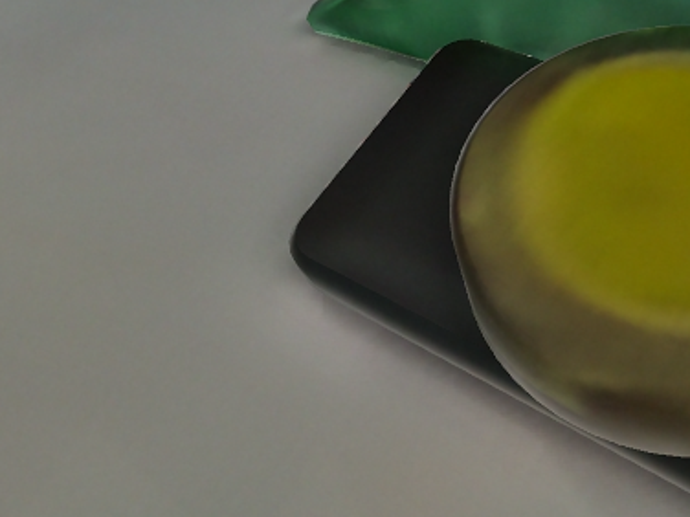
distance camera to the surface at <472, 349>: 120 millimetres.
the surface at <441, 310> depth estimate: 125 millimetres.
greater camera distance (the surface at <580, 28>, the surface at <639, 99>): The surface at <580, 28>.
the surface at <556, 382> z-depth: 96 millimetres.
